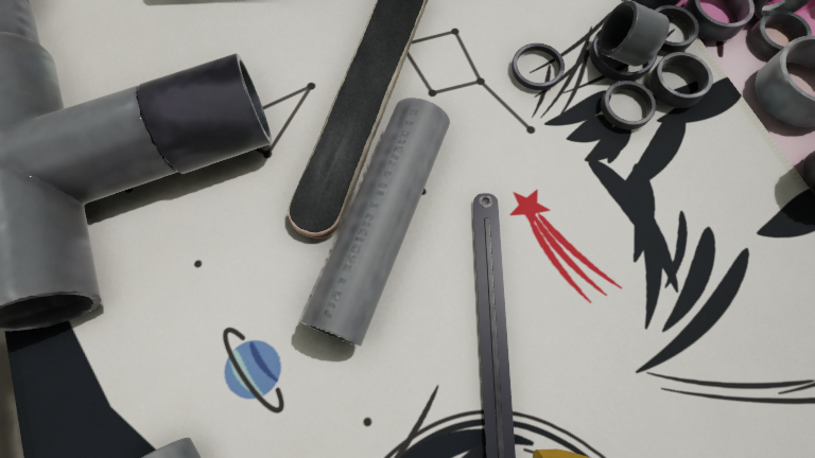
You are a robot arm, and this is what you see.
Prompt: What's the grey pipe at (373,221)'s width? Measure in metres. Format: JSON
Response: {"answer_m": 0.02}

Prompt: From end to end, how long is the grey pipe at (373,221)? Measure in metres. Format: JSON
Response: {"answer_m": 0.09}

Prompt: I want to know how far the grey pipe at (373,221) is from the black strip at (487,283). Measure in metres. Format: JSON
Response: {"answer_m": 0.05}

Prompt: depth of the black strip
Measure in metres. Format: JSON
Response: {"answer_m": 0.18}

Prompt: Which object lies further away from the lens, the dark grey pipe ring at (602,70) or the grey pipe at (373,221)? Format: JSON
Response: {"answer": "dark grey pipe ring"}

